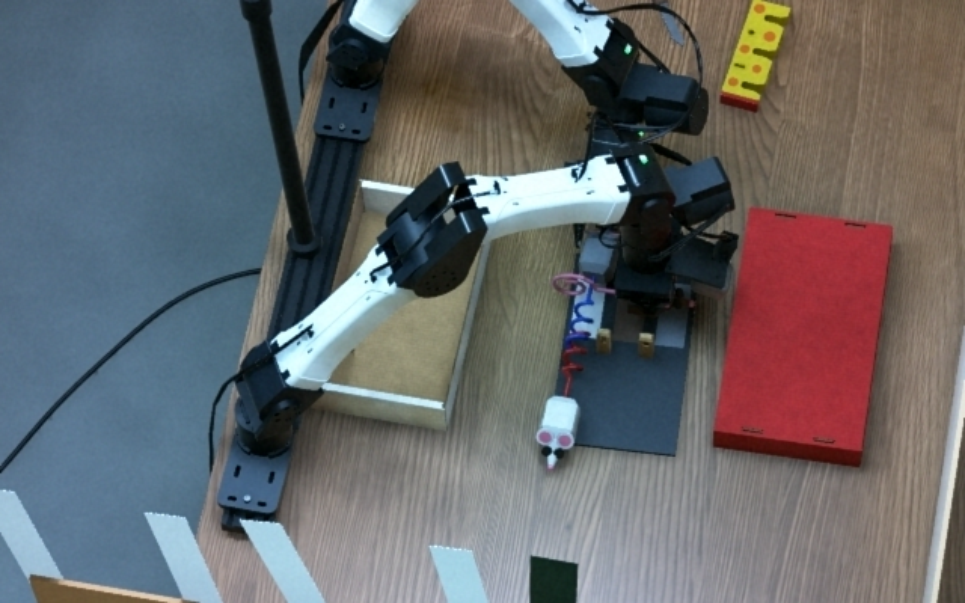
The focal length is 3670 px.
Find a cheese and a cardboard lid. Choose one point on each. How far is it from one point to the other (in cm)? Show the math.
Cheese: at (741, 71), depth ≈ 444.4 cm
Cardboard lid: at (821, 290), depth ≈ 427.3 cm
Gap across the image ≈ 27.7 cm
Depth gap = 444.4 − 427.3 = 17.1 cm
Total distance = √(gap across the image² + depth gap²) = √(27.7² + 17.1²) = 32.6 cm
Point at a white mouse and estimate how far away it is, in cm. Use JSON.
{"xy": [554, 436], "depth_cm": 420.0}
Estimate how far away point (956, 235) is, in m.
4.350
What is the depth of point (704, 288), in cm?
417.4
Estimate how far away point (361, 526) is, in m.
4.200
